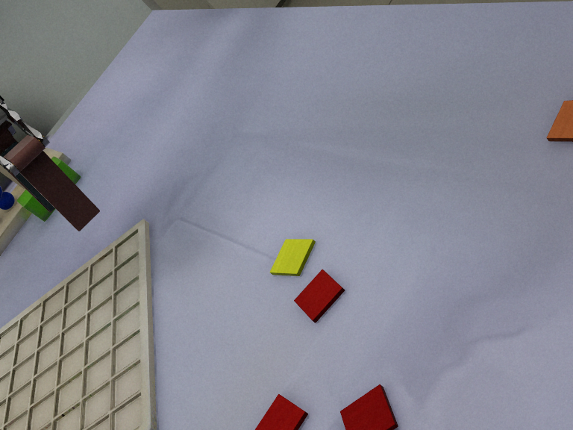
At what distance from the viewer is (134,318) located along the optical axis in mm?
586

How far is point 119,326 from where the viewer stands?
593mm

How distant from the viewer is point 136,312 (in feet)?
1.935

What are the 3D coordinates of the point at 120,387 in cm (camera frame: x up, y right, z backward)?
(-11.7, -11.3, -54.6)

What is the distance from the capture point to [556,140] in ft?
1.389

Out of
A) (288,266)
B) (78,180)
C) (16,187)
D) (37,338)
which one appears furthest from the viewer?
(16,187)

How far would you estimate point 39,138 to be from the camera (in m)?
0.522

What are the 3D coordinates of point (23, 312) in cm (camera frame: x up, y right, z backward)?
(-8.6, -23.3, -70.7)

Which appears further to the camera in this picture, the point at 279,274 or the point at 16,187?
the point at 16,187

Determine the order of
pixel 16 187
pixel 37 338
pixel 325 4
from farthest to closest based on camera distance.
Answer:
pixel 325 4 > pixel 16 187 > pixel 37 338

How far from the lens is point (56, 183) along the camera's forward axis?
1.813 feet

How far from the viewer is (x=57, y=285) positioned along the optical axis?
695 mm

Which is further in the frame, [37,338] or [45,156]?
[37,338]

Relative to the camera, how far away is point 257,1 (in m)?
2.475

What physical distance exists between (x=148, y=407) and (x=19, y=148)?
18.9 cm

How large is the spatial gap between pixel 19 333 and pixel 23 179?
14.6 centimetres

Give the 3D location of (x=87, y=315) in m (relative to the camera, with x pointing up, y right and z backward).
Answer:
(-0.079, -0.156, -0.629)

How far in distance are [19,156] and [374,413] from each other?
0.932ft

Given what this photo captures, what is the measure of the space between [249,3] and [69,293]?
1926 millimetres

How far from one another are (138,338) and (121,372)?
0.028m

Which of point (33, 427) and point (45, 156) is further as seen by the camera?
point (33, 427)

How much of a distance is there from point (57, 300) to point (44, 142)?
0.670ft

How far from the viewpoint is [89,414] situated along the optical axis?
55.1cm
